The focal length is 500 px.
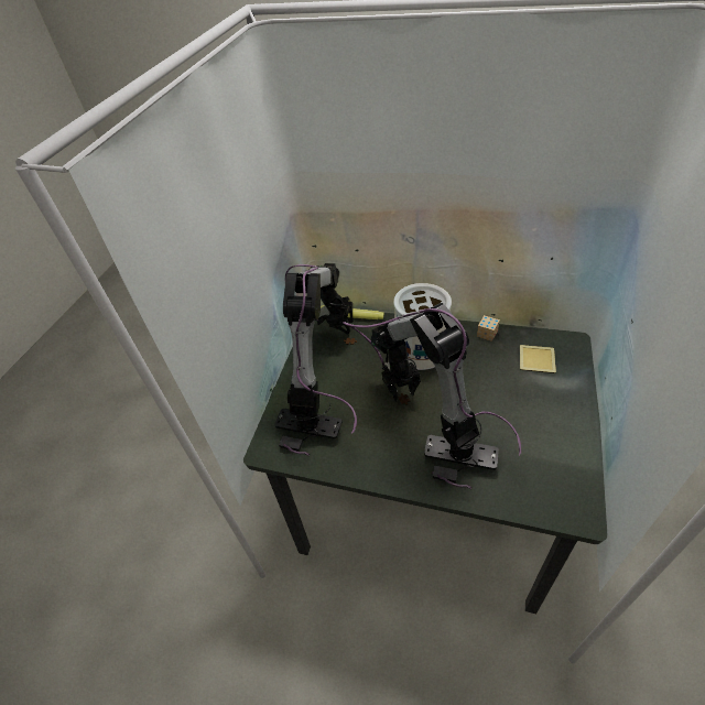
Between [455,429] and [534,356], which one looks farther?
[534,356]

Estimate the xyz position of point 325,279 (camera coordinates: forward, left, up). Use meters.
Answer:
(1.517, 0.082, 0.222)

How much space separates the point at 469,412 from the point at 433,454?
18.3 cm

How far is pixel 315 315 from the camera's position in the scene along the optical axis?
135.6cm

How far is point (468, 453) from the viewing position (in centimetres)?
136.6

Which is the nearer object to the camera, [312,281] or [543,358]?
[312,281]

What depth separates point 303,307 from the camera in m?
1.33

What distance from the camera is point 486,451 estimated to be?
1.40 m

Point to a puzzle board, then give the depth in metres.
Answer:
[531,357], 1.668 metres

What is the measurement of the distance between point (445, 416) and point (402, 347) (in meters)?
0.24

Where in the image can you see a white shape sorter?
(440, 294)

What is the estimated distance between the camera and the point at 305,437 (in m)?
1.50

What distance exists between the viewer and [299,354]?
1.39m

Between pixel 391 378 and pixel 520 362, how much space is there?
0.46m

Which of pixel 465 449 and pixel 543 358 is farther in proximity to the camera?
pixel 543 358

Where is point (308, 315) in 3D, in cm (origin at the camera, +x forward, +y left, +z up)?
(135.2, 11.7, 10.0)

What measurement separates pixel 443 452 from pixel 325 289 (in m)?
0.63

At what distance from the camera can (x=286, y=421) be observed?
153.3 centimetres

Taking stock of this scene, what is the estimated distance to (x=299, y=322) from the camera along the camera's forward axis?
1351mm
